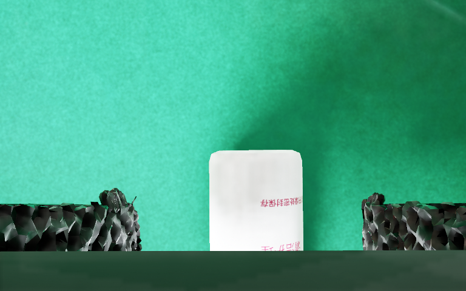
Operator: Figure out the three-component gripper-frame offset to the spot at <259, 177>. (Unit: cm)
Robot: Should be 0.3 centimetres to the right, 0.9 centimetres up and 1.3 centimetres forward.
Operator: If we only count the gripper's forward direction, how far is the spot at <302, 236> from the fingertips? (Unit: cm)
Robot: Close to 1.7 centimetres.
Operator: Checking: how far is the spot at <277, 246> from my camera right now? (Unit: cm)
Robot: Approximately 11.3 centimetres.
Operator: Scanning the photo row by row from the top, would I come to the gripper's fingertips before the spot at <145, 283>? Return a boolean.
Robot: True.
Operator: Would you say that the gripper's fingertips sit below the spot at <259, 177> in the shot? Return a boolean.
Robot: True.
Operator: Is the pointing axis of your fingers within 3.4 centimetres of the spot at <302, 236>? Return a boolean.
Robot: True
